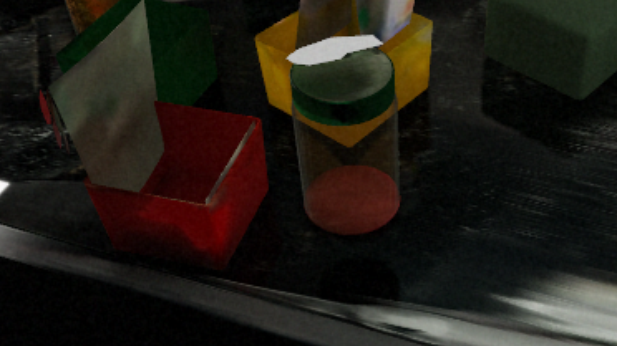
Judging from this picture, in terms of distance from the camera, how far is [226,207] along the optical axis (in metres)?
0.728

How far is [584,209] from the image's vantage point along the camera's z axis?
0.766 m

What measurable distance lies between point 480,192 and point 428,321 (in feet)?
0.538

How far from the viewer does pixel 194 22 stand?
3.053 ft

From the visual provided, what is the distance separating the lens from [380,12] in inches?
32.00

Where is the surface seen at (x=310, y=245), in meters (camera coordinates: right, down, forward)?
(0.003, 0.068, 0.767)

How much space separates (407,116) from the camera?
0.890 metres

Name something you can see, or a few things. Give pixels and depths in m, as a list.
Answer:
- red box (198, 182): 0.839 m
- clear jar (354, 174): 0.714 m

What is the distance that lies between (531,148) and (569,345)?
0.245 meters

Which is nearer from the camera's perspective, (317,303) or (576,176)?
(317,303)

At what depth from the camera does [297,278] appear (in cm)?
74.0

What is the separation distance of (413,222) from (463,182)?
7.4cm

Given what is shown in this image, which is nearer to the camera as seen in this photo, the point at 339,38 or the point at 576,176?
the point at 339,38

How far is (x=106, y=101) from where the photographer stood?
2.379 feet

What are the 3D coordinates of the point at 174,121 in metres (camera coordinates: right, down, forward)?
(-0.126, -0.050, 0.809)

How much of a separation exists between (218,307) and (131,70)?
22.4cm

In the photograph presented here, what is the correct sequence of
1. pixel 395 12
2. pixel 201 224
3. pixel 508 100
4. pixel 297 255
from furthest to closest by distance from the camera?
1. pixel 508 100
2. pixel 395 12
3. pixel 297 255
4. pixel 201 224

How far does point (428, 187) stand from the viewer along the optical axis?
807 mm
